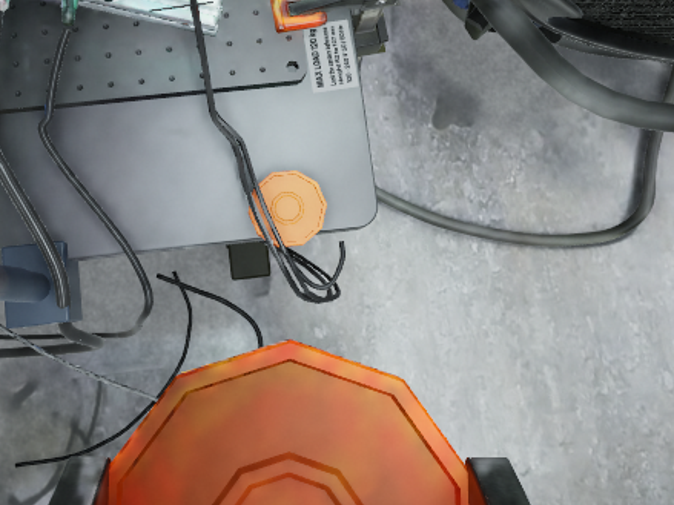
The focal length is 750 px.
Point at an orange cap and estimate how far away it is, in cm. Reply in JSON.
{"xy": [281, 192], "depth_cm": 62.1}
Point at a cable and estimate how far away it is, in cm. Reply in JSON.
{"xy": [23, 207], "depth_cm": 58.0}
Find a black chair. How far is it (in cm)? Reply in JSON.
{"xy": [599, 9], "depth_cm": 82.0}
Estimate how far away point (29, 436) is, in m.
1.294
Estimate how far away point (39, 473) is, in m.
1.286
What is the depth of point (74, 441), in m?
1.296
